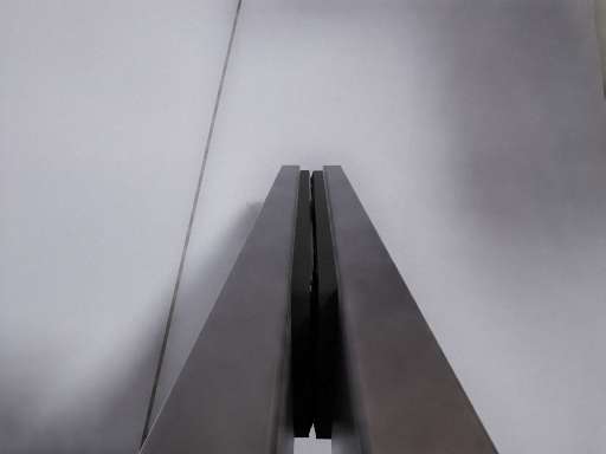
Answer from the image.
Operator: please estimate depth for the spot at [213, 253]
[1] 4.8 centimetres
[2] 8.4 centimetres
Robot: 2
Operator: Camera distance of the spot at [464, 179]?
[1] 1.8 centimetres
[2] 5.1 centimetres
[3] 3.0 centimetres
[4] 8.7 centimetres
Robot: 4
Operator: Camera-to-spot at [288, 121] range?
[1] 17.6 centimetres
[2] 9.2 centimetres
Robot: 2
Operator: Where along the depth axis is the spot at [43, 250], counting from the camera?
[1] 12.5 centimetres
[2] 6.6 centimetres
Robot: 2
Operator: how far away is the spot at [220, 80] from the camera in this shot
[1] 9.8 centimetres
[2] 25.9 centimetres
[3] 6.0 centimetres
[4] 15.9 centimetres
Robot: 1
